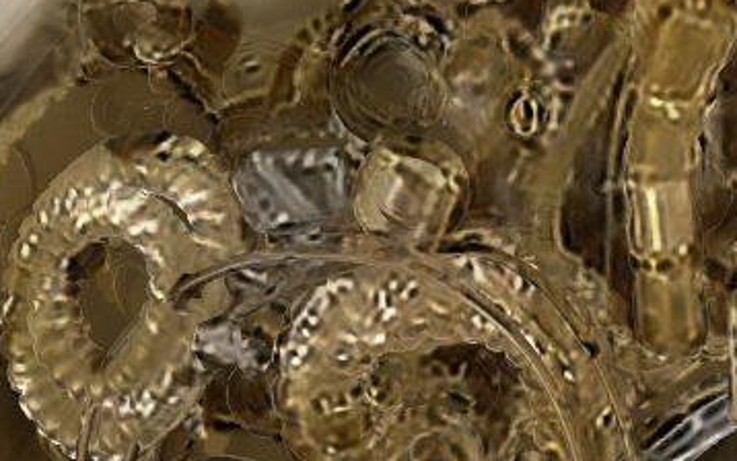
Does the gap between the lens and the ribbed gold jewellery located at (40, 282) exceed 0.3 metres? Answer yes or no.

No.

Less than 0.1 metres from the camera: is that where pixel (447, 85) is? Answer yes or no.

No.

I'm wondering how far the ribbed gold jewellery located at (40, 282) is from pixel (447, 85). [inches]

About 2.4 inches.

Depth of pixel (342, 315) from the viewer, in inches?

About 5.4 inches.

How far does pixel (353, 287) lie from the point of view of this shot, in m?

About 0.138 metres.

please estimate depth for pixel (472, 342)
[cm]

About 14.1 centimetres.

